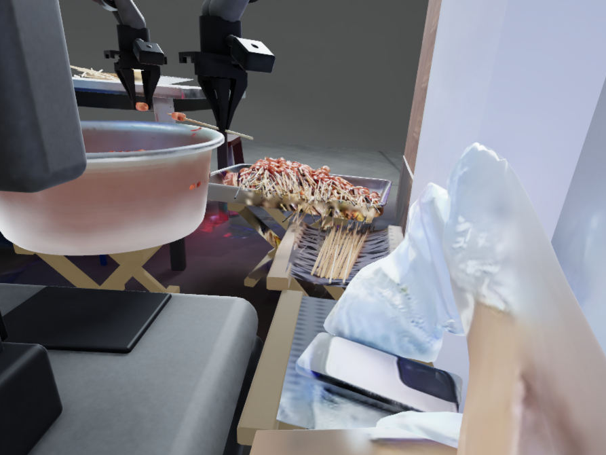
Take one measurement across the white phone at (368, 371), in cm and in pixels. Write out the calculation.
Physical size ≈ 17.0 cm
Edge pixels: (304, 350), (460, 402)
Size in pixels = √((460 − 304)² + (402 − 350)²) = 164 px
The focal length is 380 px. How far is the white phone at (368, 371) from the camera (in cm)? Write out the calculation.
Distance = focal length × physical size / size in pixels = 380 × 17.0 / 164 = 39.4 cm
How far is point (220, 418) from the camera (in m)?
0.42
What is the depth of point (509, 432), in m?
0.19
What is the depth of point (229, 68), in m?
0.52
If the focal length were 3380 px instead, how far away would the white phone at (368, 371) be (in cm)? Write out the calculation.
Distance = focal length × physical size / size in pixels = 3380 × 17.0 / 164 = 350.4 cm
